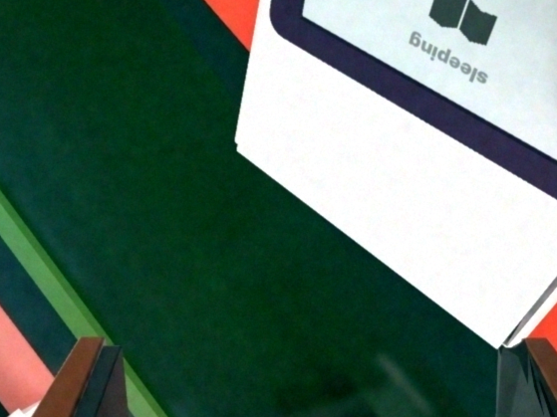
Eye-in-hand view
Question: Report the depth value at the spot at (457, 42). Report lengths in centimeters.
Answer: ~17.2 centimetres.

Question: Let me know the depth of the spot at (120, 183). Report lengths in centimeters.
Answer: ~43.1 centimetres.

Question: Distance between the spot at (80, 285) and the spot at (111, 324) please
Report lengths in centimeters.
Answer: ~4.0 centimetres.

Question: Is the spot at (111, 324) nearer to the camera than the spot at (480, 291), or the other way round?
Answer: The spot at (480, 291).

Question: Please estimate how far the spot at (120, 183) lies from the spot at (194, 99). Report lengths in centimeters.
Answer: ~11.6 centimetres.

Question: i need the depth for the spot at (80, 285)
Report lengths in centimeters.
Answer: ~56.4 centimetres.

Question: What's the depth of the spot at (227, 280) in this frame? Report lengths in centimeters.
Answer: ~40.4 centimetres.

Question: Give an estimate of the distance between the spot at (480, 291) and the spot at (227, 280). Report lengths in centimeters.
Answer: ~20.4 centimetres.

